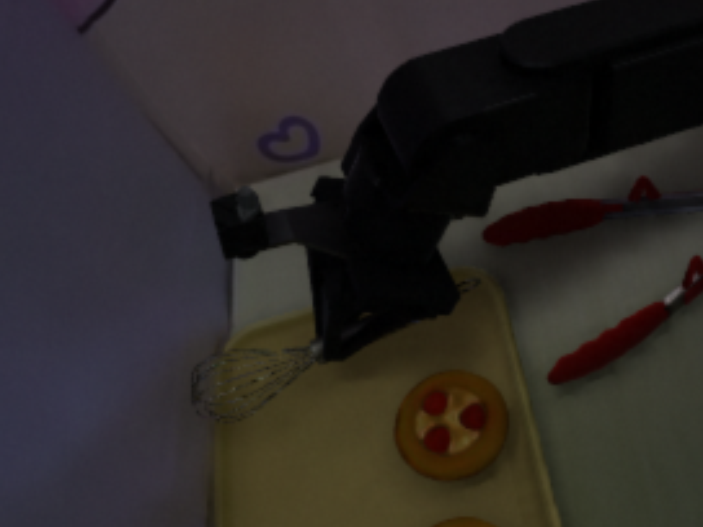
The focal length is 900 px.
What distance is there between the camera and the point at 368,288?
0.494 metres

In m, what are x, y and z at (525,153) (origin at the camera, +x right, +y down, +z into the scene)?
(0.093, -0.059, 0.477)

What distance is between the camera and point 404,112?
1.538 ft

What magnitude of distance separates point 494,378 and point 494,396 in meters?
0.038

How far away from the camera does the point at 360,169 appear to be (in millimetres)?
493

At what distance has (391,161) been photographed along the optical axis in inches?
19.76

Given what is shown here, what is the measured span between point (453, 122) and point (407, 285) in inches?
4.11

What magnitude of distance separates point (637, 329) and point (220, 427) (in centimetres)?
28.9

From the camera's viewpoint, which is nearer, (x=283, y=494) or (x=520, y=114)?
(x=520, y=114)

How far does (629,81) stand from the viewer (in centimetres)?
46.0

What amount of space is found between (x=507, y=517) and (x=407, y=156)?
0.753ft

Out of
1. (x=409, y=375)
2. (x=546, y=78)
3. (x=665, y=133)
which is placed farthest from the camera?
(x=409, y=375)

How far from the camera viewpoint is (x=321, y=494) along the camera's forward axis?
0.588m

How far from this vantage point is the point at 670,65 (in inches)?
18.12

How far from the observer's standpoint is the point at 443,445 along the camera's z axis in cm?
54.5

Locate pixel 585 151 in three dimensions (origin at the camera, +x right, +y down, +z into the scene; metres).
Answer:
(0.133, -0.064, 0.502)

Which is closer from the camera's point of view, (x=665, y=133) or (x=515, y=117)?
(x=515, y=117)

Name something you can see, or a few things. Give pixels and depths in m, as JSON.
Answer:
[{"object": "tart", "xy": [440, 448], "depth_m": 0.545}]
